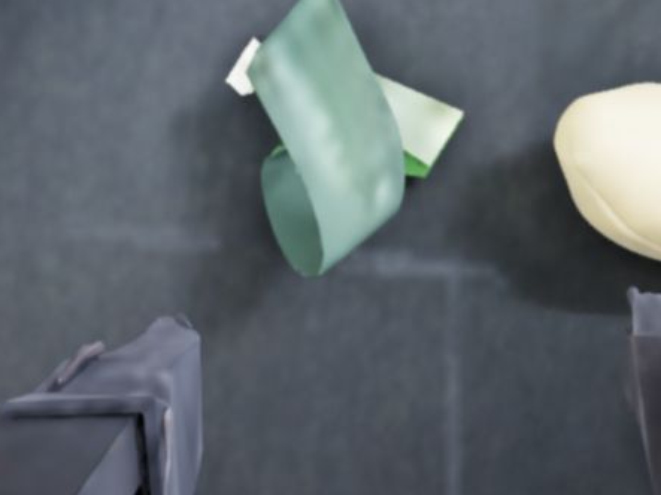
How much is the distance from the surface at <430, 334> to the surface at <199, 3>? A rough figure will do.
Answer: roughly 3 inches
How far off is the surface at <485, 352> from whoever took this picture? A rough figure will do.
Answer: 11 inches.
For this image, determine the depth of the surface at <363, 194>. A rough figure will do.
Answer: It's about 9 inches away.
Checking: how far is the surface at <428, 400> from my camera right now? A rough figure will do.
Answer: Around 11 inches.
